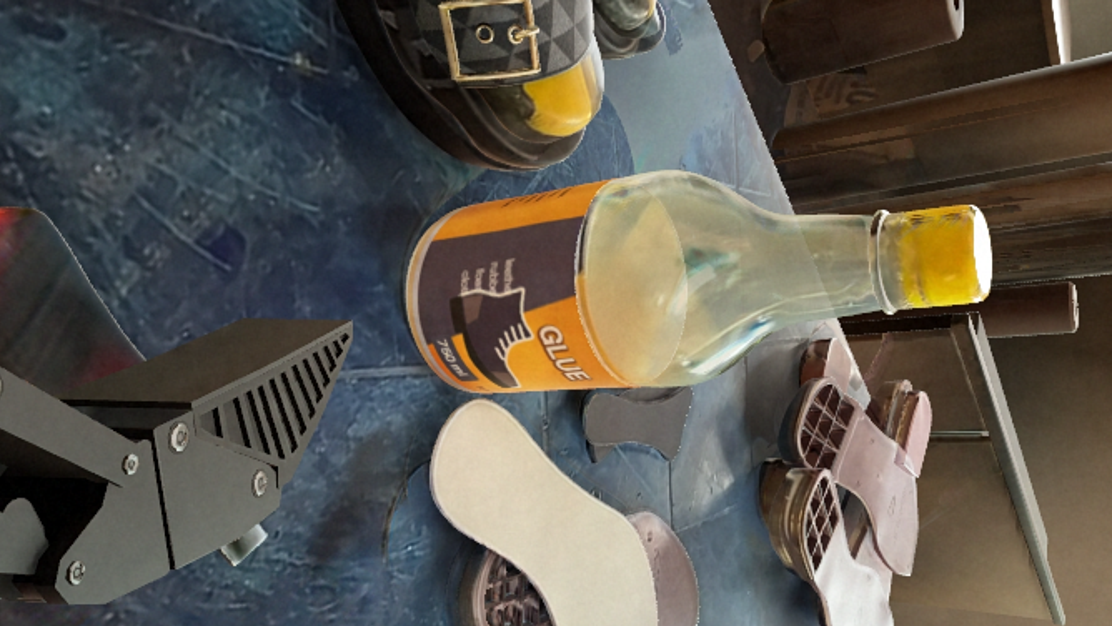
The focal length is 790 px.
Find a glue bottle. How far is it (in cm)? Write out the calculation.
Pixel: (490, 297)
Edge pixels: (640, 173), (658, 386)
Apparent span = √((658 - 640)² + (386 - 173)²) = 214 px
True span ≈ 8.6 cm
Depth = focal length · true span / apparent span = 790 · 8.6 / 214 = 31.7 cm
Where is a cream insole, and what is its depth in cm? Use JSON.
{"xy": [523, 511], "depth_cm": 40.4}
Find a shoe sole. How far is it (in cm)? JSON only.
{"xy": [503, 620], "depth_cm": 39.5}
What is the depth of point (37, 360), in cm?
22.6
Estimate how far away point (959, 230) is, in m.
0.258
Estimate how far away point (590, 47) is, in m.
0.384
